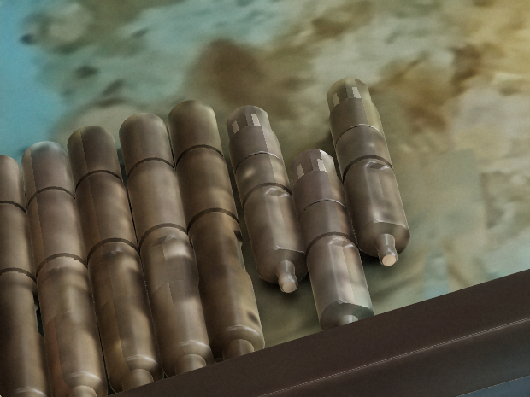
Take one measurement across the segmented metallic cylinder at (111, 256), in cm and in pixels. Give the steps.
Physical size ~ 1.7 cm
Endpoints: (87, 262), (138, 251)
Size in pixels = sqrt((138 - 87)**2 + (262 - 251)**2) = 52 px
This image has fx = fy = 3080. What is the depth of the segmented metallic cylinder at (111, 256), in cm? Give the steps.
Depth = focal length * physical size / size in pixels = 3080 * 1.7 / 52 = 100.7 cm
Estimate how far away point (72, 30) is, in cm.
117.1
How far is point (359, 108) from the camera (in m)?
1.054
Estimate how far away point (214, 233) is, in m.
1.015
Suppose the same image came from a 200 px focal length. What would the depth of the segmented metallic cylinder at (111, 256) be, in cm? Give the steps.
Depth = focal length * physical size / size in pixels = 200 * 1.7 / 52 = 6.5 cm
